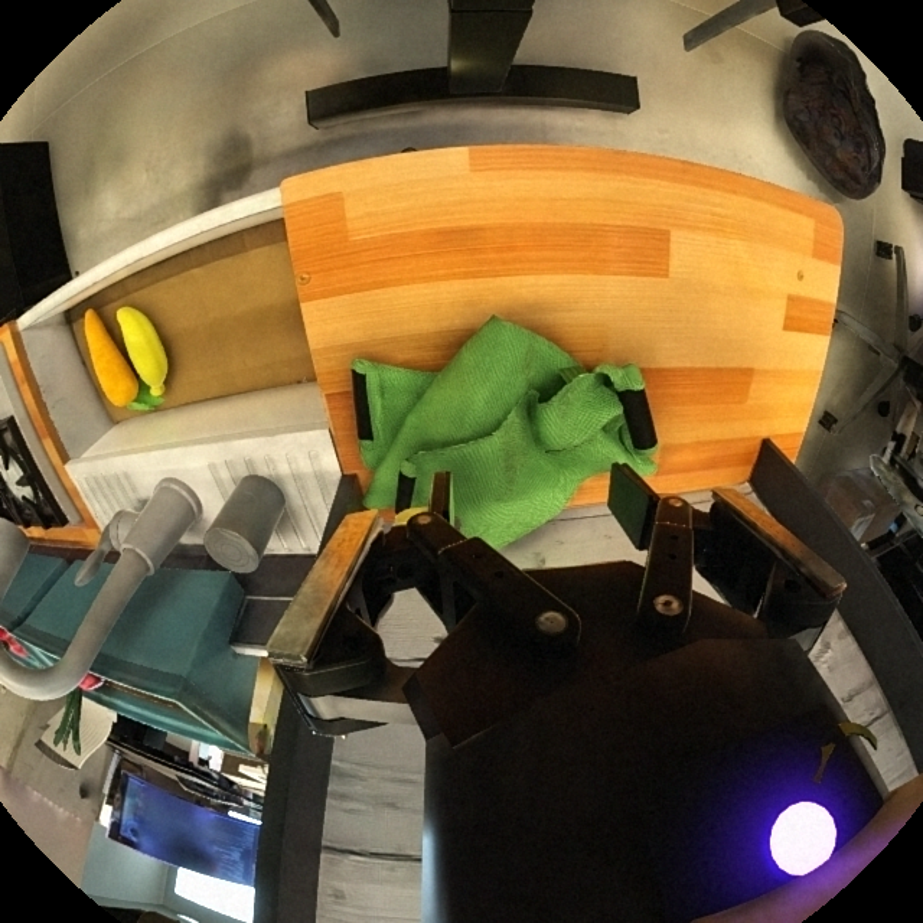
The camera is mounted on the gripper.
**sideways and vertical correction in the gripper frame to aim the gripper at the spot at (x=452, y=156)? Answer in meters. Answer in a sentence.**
The alignment correction needed for the spot at (x=452, y=156) in the gripper's frame is 0.035 m left and 0.158 m up.

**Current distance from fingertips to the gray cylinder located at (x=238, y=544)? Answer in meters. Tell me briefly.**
Roughly 0.190 m.

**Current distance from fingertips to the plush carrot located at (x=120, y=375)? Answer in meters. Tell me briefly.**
Roughly 0.391 m.

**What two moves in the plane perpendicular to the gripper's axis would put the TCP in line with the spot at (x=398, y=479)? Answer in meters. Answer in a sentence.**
The sideways and vertical offset from the gripper's axis to the spot at (x=398, y=479) is 0.068 m left and 0.029 m down.

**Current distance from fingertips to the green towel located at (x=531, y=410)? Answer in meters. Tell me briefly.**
Roughly 0.067 m.

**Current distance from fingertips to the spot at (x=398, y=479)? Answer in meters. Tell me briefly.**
Roughly 0.098 m.

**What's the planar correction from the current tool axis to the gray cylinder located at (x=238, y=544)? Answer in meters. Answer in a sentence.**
It's 0.176 m left and 0.064 m down in the gripper's frame.

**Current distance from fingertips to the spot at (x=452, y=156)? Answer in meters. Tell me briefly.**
Roughly 0.171 m.

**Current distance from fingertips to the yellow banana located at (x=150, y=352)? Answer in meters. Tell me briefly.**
Roughly 0.343 m.

